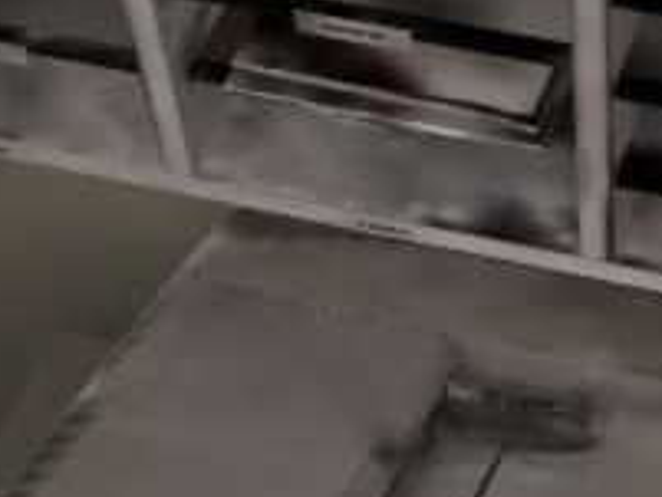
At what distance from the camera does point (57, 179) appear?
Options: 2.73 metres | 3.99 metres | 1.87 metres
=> 1.87 metres
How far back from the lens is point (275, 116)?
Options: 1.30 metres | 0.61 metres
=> 1.30 metres
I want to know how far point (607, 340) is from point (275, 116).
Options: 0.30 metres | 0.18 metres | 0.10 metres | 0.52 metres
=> 0.30 metres
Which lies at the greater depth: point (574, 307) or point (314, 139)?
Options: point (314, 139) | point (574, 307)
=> point (574, 307)
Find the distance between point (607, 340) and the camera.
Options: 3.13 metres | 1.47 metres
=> 1.47 metres
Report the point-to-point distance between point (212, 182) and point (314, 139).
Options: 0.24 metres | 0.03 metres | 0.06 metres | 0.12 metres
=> 0.06 metres
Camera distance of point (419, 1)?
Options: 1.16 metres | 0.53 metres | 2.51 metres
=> 1.16 metres
